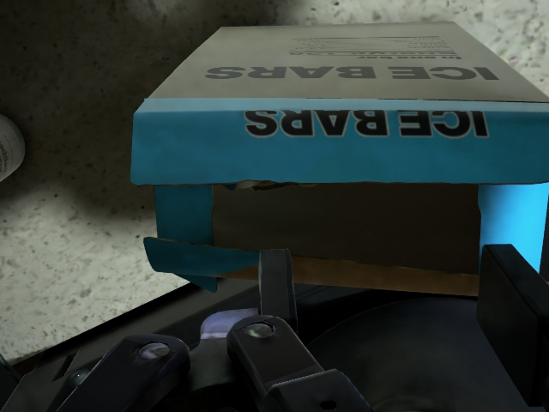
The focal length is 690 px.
1. The ice bar box located at (438, 185) is how far from the camera?
13.6 inches.
2. Of the point at (248, 28) and the point at (188, 403), which lies nearer to the camera?
The point at (188, 403).
3. nearer the camera? the point at (31, 114) or the point at (442, 336)
The point at (442, 336).
4. Ranking the point at (220, 115) and the point at (125, 215) by distance from the camera, which comes out farther?
The point at (125, 215).
5. How far off is the point at (90, 233) from whoever took this picture?
19.1 inches.
6. What distance separates the ice bar box located at (438, 185) from the point at (220, 115)?
7.0 inches.
